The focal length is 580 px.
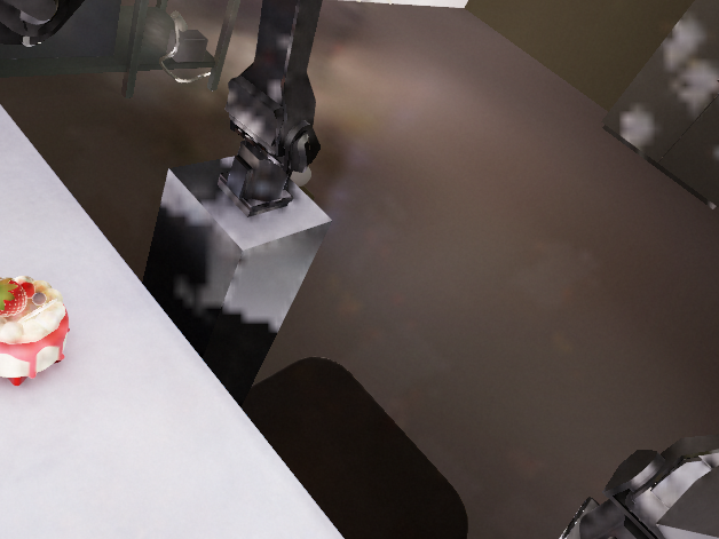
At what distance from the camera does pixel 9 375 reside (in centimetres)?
39.6

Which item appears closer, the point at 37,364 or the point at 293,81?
the point at 37,364

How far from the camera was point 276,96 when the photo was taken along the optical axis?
0.54 m

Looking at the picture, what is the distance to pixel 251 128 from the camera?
570 millimetres

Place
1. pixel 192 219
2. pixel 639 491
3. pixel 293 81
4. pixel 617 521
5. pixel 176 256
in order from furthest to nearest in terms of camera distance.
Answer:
1. pixel 176 256
2. pixel 192 219
3. pixel 293 81
4. pixel 617 521
5. pixel 639 491

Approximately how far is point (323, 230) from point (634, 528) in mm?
439

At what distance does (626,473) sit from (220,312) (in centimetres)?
44.2

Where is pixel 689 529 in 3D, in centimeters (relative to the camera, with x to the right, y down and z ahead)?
(7.5, 5.9, 13.4)

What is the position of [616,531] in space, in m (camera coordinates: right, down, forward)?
(0.203, 0.207, 0.464)

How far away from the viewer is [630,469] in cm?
46.2

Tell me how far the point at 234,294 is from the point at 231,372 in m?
0.21

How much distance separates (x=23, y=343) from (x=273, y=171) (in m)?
0.32

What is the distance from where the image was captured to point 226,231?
0.62 metres

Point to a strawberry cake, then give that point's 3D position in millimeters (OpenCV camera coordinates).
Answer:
[28, 322], at (-222, 35, 385)

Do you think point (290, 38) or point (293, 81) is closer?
point (290, 38)

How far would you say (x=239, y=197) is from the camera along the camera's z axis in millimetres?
641

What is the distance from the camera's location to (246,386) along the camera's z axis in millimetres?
916

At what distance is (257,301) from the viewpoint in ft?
2.37
